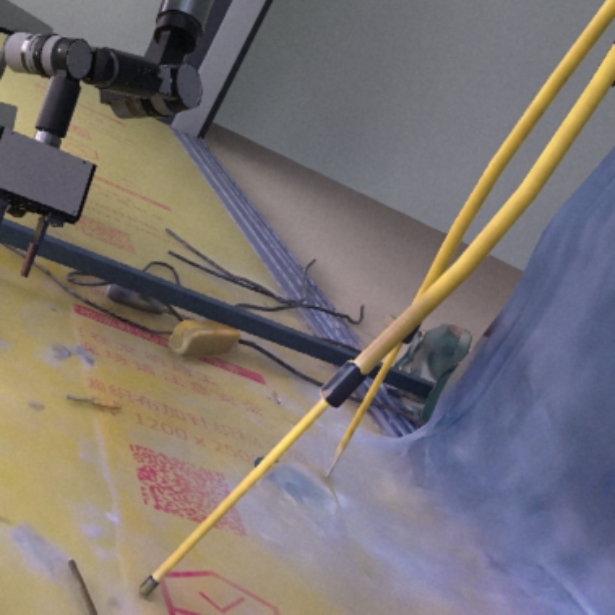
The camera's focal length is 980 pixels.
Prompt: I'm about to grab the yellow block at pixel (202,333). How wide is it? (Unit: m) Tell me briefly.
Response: Around 0.06 m, I'd say.

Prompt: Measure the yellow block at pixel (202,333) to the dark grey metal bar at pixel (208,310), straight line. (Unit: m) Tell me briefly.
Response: My estimate is 0.06 m.

